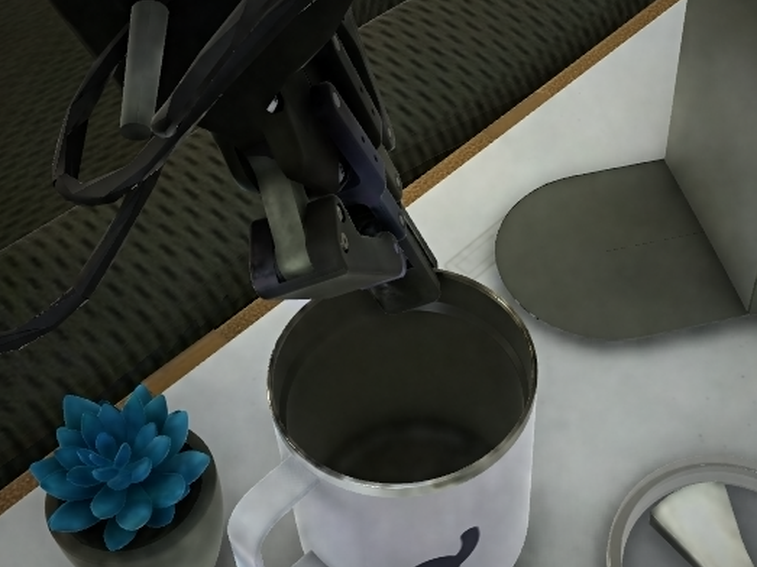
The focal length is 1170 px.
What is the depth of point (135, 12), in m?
0.264
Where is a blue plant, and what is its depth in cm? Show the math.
Position in the image: (164, 488)
Opposite edges: (39, 480), (220, 480)
Size in pixels = 220 - 39 = 181 px
Actual size ≈ 6.2 cm
Distance from the camera = focal length * actual size / size in pixels = 1170 * 6.2 / 181 = 40.1 cm
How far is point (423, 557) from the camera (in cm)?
38.4
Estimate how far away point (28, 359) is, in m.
0.606
